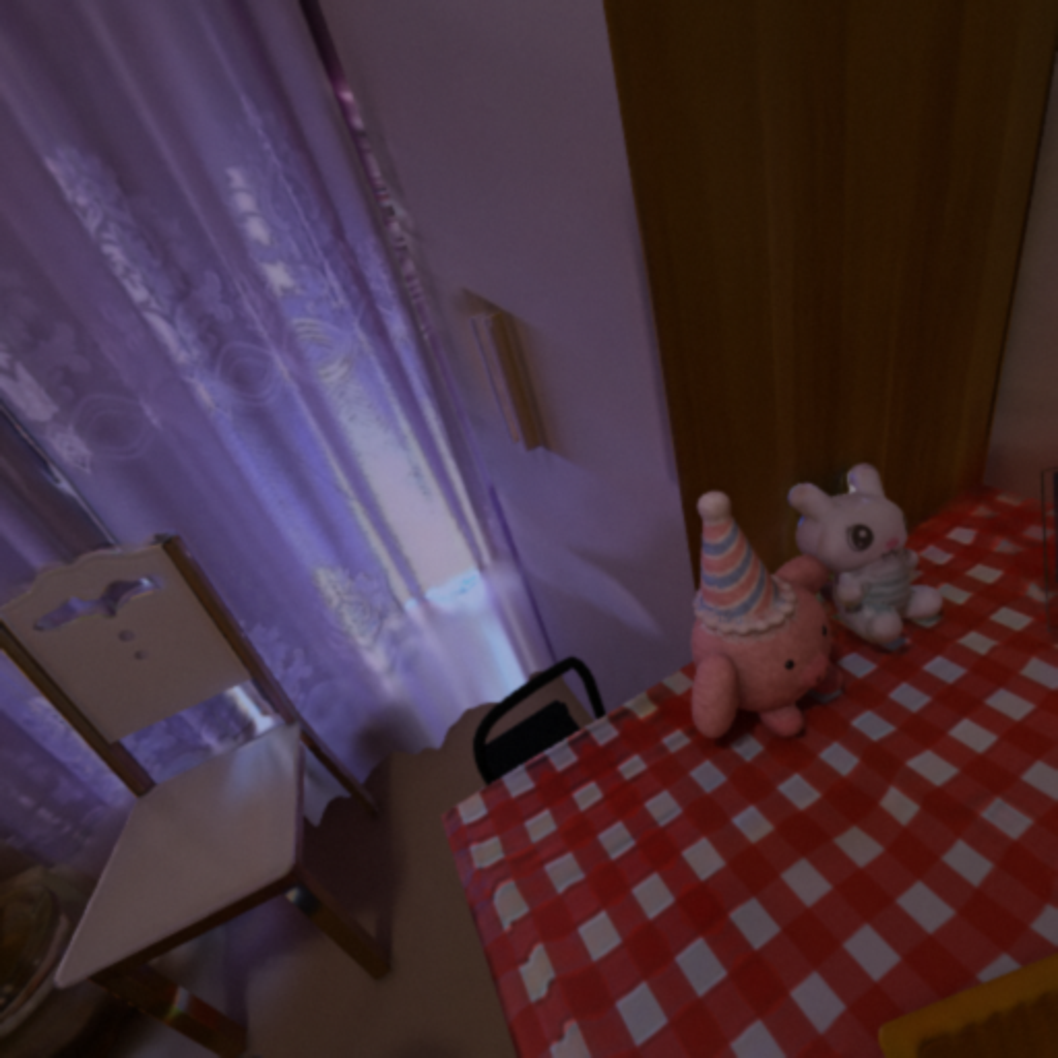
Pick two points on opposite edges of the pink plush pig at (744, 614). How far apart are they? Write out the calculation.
True size ≈ 12.1 cm
Edge pixels: (694, 614), (826, 614)
Size in pixels = 826 − 694 = 132 px
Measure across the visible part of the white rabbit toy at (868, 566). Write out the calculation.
True size ≈ 15.2 cm
Edge pixels: (834, 496), (900, 633)
Size in pixels = √((900 − 834)² + (633 − 496)²) = 152 px
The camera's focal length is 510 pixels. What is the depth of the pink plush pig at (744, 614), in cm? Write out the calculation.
Depth = focal length × true size / size in pixels = 510 × 12.1 / 132 = 46.8 cm
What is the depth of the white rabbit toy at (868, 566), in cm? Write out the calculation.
Depth = focal length × true size / size in pixels = 510 × 15.2 / 152 = 51.0 cm
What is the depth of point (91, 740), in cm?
103.7
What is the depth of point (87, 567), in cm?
96.3
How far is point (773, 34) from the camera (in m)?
0.375
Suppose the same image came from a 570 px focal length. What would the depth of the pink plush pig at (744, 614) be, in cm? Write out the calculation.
Depth = focal length × true size / size in pixels = 570 × 12.1 / 132 = 52.2 cm
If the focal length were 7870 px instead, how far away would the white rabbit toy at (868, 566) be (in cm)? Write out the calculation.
Depth = focal length × true size / size in pixels = 7870 × 15.2 / 152 = 787.0 cm
